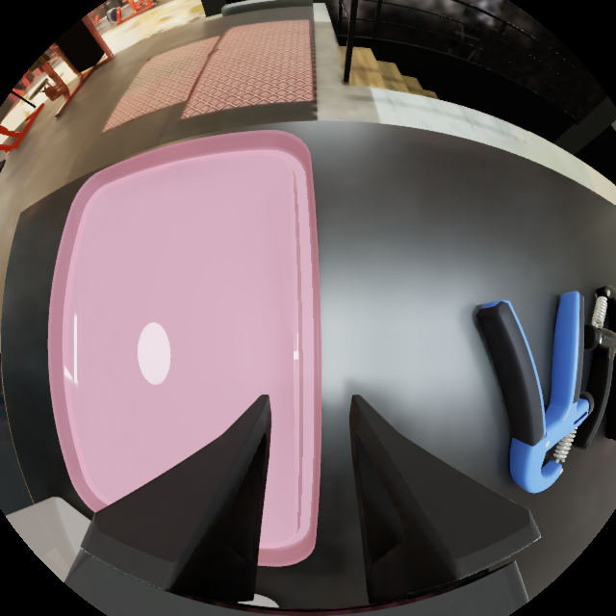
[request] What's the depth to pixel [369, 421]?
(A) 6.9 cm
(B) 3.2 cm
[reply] A
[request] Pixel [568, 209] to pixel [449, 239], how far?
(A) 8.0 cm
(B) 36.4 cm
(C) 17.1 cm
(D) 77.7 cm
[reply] C
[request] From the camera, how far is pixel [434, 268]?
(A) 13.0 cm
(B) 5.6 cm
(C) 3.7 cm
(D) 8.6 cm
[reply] A
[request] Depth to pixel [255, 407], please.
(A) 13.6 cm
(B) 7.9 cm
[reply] B
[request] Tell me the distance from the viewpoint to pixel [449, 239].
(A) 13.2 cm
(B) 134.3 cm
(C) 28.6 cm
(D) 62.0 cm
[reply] A
